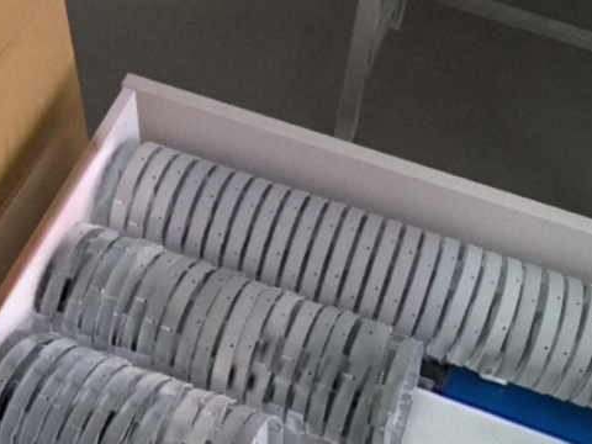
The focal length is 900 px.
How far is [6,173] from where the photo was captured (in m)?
0.798

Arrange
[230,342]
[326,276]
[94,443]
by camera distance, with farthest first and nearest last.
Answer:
[326,276] > [230,342] > [94,443]

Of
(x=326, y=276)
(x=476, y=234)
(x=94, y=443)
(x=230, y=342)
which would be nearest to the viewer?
(x=94, y=443)

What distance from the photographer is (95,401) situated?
0.668 meters

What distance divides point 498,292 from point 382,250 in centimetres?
10.4

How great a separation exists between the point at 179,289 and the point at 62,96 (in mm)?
252

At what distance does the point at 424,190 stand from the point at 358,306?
0.118 metres

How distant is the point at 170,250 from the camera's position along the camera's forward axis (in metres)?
0.779

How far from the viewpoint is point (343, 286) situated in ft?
2.551

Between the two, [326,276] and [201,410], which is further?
[326,276]

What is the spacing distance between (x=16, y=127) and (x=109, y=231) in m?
0.123

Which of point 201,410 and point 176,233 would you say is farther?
point 176,233

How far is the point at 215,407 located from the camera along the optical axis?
68.0 cm

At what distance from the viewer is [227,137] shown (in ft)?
2.687

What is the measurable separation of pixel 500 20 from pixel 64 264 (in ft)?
5.097

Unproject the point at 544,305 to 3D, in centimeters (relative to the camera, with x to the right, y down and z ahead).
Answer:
(21.0, 7.0, 74.9)

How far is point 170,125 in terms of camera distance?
0.832m

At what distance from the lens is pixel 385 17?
1.940 m

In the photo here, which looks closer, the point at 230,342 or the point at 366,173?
the point at 230,342

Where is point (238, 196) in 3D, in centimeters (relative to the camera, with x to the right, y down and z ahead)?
(-5.0, -2.2, 78.6)

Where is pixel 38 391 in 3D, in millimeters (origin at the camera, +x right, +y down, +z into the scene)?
(-190, 125, 668)

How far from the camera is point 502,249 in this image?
81.8 cm

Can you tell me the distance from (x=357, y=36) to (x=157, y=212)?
1010 millimetres
